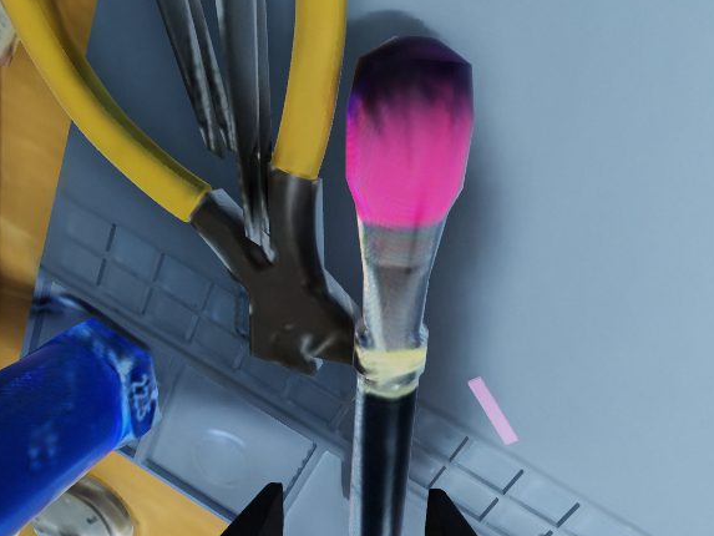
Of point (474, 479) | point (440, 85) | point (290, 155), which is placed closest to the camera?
point (440, 85)

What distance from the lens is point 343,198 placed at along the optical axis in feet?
0.334

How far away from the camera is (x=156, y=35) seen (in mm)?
102

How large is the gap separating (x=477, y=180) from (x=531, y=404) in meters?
0.053

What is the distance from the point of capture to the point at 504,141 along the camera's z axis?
0.293ft

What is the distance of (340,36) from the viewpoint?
0.284 ft

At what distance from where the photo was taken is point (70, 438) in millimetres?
109

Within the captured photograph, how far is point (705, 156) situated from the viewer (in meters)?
0.081

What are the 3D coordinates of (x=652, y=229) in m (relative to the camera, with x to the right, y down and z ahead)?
(0.057, -0.007, 0.087)

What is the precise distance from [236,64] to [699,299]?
104 millimetres

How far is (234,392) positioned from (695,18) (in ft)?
0.423

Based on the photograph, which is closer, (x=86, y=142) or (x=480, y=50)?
(x=480, y=50)

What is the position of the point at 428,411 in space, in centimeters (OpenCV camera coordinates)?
(1.8, 3.5, 11.2)

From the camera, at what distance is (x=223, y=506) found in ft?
0.475

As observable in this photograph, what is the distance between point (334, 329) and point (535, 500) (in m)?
0.066

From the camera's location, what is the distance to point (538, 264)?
0.095 metres
